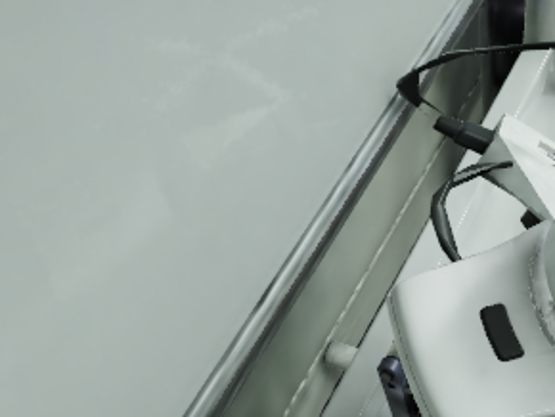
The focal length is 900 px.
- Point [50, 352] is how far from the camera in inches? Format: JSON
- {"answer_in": 9.7}
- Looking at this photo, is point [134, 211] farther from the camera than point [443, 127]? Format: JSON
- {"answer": false}
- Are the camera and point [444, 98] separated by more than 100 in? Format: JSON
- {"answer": false}
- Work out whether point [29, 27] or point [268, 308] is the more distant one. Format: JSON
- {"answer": "point [268, 308]"}
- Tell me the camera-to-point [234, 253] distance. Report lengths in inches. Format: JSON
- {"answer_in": 12.8}
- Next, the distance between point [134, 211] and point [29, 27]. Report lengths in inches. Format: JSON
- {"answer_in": 2.7}
